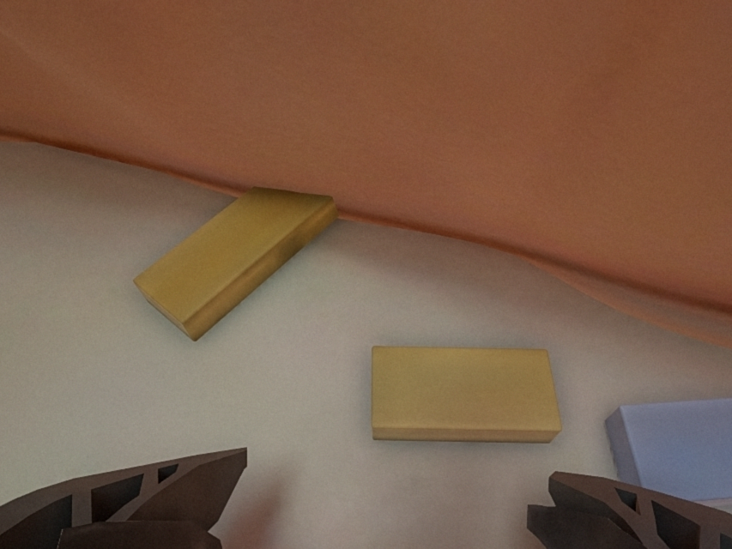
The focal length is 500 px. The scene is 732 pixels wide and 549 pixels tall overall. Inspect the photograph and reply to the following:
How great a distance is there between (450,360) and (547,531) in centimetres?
6.7

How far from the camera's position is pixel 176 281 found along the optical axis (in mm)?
182

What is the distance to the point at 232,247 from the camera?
0.621 ft

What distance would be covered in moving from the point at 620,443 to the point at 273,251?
134 mm

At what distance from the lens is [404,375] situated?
6.28 inches

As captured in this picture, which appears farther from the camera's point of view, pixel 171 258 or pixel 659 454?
pixel 171 258

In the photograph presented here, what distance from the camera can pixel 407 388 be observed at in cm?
15.7

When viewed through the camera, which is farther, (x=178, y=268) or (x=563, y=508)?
(x=178, y=268)

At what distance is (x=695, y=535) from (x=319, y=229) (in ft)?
0.523

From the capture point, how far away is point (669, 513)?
84mm

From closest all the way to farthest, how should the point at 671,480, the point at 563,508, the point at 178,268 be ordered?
the point at 563,508, the point at 671,480, the point at 178,268

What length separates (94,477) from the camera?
0.093 metres

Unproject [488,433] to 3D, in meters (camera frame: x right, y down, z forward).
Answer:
(0.038, 0.049, 0.153)

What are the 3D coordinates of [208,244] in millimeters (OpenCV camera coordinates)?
(-58, -11, 191)

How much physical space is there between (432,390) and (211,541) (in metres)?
0.076

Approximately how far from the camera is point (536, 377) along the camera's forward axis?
0.517 ft

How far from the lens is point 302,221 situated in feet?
0.639
